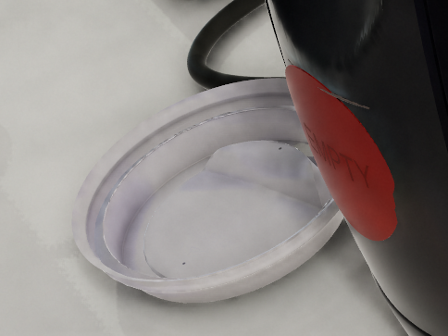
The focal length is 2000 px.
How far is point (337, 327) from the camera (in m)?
0.56
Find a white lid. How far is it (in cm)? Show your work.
Pixel: (194, 216)
Endpoints: (81, 252), (310, 156)
Apparent size = √((310 - 81)² + (252 - 156)²) = 248 px
Real size ≈ 7.6 cm
Depth = focal length × real size / apparent size = 2000 × 7.6 / 248 = 61.3 cm
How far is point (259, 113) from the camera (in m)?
0.64
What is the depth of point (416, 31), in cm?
44.5
